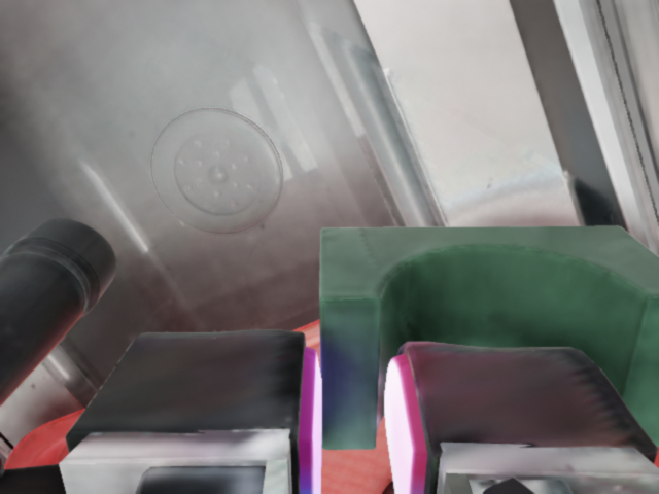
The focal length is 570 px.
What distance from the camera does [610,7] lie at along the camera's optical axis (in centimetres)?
15.7

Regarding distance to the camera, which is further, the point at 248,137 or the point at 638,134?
the point at 248,137

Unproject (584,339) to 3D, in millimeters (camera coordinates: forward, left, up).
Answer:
(101, -45, -16)

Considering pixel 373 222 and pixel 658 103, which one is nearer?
pixel 658 103

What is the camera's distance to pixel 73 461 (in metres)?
0.061

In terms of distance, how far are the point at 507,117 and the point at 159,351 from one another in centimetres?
15.3

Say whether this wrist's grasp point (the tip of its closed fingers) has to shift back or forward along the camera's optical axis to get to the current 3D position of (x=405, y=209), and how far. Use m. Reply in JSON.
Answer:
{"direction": "forward", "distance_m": 0.106}

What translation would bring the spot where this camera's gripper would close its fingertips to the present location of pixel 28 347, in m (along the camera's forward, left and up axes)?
(0.008, 0.062, 0.002)

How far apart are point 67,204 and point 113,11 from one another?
9.0cm

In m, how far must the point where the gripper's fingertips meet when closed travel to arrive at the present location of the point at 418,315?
0.016

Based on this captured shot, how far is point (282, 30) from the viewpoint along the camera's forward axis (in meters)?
0.240

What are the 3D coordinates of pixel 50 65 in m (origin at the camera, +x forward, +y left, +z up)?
(0.251, 0.123, 0.080)

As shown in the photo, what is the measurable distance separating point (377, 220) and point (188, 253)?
3.86 inches

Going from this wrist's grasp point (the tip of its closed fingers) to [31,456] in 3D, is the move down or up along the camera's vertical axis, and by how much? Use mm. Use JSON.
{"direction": "down", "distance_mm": 70}

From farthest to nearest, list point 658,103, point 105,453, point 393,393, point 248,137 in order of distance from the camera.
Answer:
point 248,137 → point 658,103 → point 393,393 → point 105,453

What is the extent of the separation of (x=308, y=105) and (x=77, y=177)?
4.58 inches

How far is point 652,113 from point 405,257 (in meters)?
0.113

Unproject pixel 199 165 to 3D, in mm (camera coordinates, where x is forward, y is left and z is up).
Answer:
(268, 62, 39)

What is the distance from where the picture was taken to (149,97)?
0.256 metres

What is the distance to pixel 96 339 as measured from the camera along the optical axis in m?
0.258

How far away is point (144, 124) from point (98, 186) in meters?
0.041

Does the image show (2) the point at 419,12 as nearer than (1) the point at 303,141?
Yes

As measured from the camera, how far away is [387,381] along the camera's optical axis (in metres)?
0.091

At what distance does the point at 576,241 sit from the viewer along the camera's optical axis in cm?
10.5

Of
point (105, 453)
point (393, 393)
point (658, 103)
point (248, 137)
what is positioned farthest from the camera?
point (248, 137)

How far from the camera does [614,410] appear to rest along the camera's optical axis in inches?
2.86

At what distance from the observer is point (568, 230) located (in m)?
0.110
